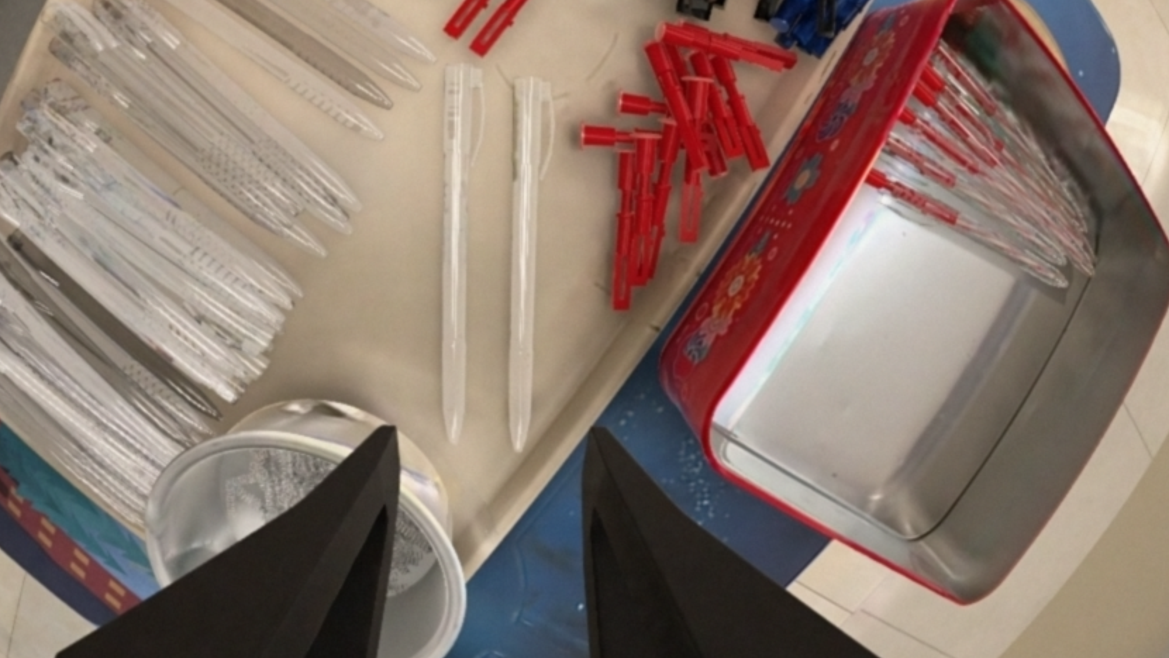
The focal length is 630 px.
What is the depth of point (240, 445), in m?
0.172
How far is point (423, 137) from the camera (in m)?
0.215
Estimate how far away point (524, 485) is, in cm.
23.1
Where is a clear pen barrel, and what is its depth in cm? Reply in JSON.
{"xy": [226, 255], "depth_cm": 20.6}
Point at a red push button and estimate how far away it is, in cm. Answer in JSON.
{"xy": [644, 172], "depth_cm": 20.5}
